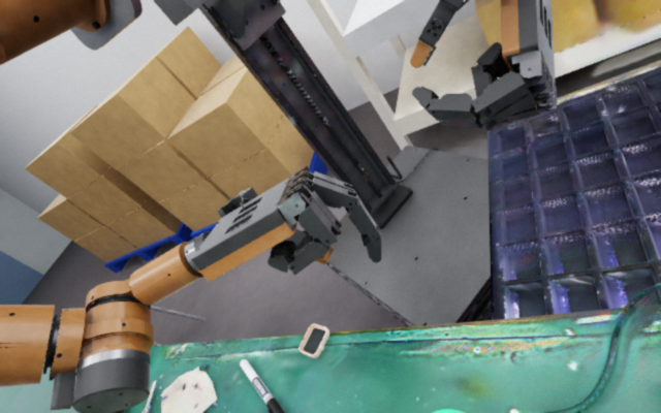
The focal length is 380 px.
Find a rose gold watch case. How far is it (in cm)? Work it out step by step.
Location: (315, 343)
Edges: (307, 355), (322, 326)
Apparent size = sqrt((322 - 307)^2 + (355 - 326)^2) = 33 px
Actual size: about 4.5 cm
Depth = focal length * actual size / apparent size = 380 * 4.5 / 33 = 51.8 cm
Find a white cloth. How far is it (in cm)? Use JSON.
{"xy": [195, 396], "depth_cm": 59.6}
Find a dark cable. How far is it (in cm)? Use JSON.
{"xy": [611, 349], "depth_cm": 33.7}
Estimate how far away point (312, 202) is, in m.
0.410
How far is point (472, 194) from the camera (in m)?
1.084
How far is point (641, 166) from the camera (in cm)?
59.8
